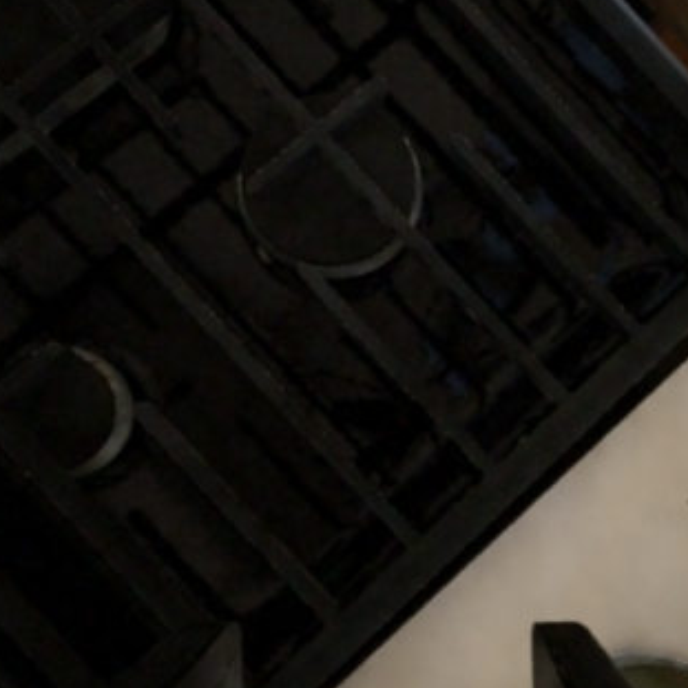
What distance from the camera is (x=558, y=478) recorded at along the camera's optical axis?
22.1 cm

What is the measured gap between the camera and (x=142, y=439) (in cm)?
28.7

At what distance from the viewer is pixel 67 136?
0.334m

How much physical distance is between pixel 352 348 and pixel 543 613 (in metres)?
0.192

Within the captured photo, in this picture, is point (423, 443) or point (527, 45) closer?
point (423, 443)

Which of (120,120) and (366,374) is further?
(120,120)

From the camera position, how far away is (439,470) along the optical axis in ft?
0.811

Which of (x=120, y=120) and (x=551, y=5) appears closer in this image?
(x=551, y=5)

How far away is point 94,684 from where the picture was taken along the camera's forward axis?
0.204 meters

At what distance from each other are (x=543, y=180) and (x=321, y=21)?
0.177m

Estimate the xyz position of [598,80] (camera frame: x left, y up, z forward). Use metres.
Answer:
(-0.159, 0.156, 0.270)

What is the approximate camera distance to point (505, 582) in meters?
0.211

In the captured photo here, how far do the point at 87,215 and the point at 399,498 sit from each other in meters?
0.259

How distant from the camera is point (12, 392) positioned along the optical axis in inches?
9.18

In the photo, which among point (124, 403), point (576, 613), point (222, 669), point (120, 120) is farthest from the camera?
point (120, 120)

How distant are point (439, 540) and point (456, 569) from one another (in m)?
0.049

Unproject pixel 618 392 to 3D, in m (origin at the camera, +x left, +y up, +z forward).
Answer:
(-0.140, -0.025, 0.197)

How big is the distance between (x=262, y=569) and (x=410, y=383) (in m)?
0.153

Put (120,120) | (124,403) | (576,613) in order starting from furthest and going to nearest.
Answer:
(120,120) → (124,403) → (576,613)

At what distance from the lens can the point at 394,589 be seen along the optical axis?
0.615 ft

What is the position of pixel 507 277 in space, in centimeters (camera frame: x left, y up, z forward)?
(-11.1, 4.0, 28.1)

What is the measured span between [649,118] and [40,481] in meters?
0.379

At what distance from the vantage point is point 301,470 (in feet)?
0.893
